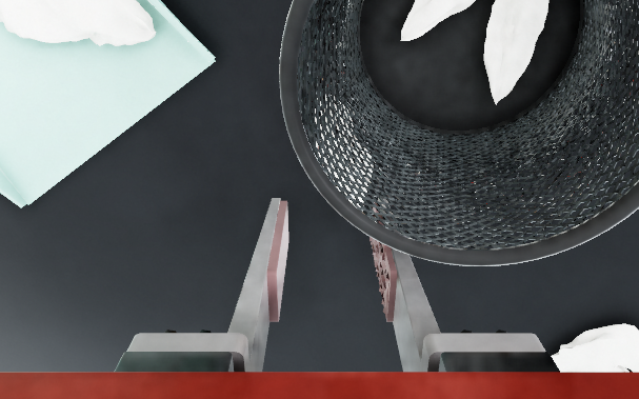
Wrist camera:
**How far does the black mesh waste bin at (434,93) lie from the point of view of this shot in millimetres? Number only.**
197

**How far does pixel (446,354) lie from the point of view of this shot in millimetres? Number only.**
103

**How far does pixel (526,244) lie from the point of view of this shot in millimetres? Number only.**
122

